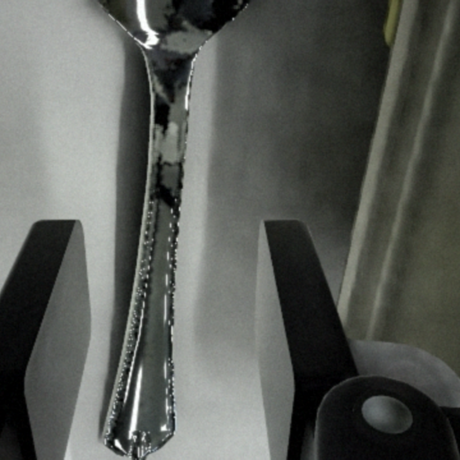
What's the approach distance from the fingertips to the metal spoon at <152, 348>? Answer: To be level with the metal spoon at <152, 348>, the gripper must still advance 45 mm.
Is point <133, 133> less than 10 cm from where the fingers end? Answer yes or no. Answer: yes
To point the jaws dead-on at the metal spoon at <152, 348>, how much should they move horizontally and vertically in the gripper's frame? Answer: The sideways and vertical offset from the gripper's axis to the metal spoon at <152, 348> is 6 mm left and 50 mm down.
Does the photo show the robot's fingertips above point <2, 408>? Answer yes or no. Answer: Yes.
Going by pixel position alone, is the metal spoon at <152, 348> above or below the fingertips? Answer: The metal spoon at <152, 348> appears below the fingertips in the photo.
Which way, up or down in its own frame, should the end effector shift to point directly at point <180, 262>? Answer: In the tool frame, pointing straight at point <180, 262> requires the gripper to move down.
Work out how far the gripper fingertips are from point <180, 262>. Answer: From the end effector fingertips to point <180, 262> it is 59 mm.
